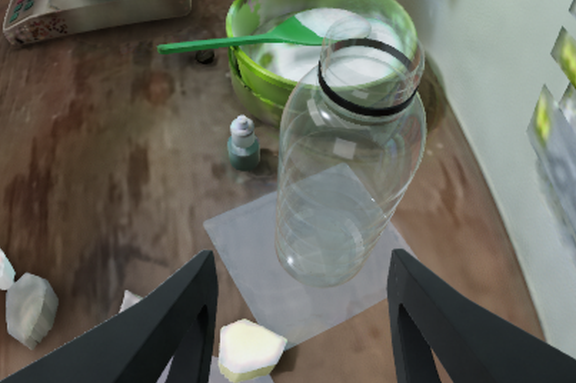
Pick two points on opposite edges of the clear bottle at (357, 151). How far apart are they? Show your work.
Real span: about 6.0 cm
Opposite edges: (278, 148), (422, 155)
Span in pixels = sqrt((422 - 278)^2 + (155 - 148)^2) = 144 px
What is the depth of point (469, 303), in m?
0.073
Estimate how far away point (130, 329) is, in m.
0.068
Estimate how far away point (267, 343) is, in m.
0.257
